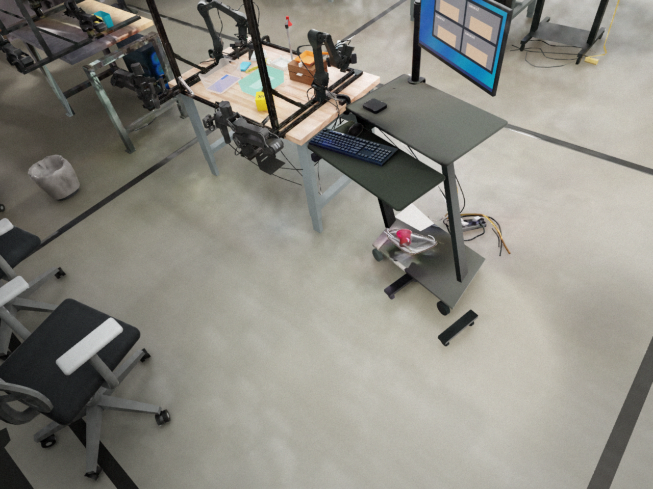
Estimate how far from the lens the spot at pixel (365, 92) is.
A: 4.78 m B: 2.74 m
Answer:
B: 2.74 m
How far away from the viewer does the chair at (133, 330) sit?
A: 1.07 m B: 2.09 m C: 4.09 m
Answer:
B: 2.09 m
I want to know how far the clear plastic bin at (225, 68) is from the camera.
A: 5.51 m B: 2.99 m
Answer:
B: 2.99 m
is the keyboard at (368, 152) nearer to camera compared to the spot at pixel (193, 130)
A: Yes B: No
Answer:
A: Yes
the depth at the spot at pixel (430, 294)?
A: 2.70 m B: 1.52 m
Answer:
A: 2.70 m
